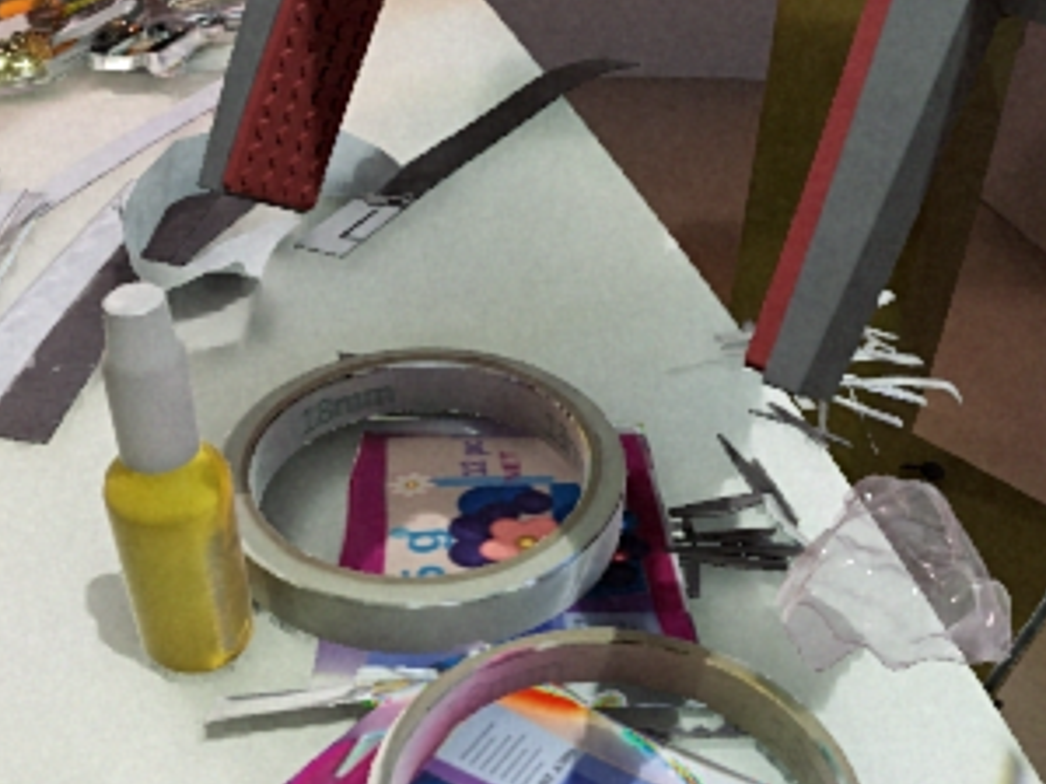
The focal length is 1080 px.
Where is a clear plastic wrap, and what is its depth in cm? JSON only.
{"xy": [893, 575], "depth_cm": 20.3}
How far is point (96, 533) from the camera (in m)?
0.238
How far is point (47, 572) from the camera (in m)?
0.227
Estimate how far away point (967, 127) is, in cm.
67.9
